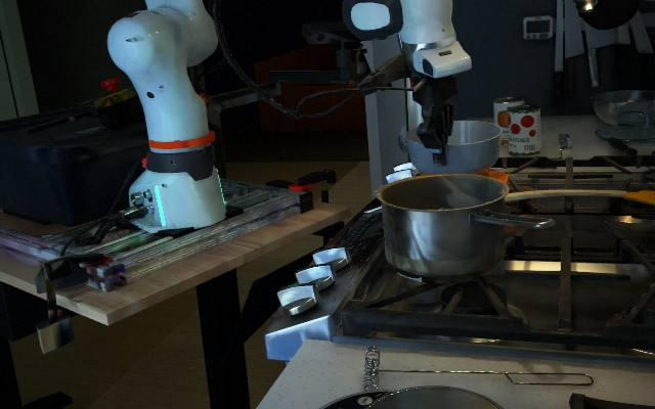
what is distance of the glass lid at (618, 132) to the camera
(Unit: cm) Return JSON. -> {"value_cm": 176}
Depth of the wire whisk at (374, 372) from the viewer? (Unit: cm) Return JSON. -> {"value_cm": 78}
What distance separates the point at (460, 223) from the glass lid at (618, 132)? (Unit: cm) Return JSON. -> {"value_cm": 105}
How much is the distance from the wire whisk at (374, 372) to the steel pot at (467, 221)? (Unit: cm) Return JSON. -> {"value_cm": 23}
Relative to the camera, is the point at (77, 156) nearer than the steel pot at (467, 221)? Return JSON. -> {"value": false}
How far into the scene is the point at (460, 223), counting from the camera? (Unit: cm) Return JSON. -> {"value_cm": 88}
